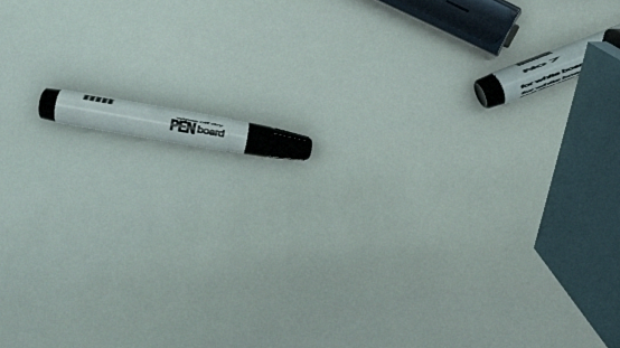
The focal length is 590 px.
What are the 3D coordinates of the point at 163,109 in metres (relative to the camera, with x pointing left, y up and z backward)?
(0.072, 0.032, -0.281)

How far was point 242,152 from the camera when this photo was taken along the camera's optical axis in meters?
0.290

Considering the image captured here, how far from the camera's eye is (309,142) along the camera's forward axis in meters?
0.293

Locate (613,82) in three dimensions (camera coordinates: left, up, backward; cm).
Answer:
(-3.1, 1.0, -6.5)

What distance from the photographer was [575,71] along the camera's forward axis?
0.297 meters

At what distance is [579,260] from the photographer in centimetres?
7.3

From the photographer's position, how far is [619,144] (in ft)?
0.212

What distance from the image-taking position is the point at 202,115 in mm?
284

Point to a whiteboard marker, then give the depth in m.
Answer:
(160, 129), 0.277 m

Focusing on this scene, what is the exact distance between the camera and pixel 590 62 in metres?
0.068

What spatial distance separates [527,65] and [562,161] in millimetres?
239

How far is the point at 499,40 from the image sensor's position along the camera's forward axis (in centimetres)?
29.0
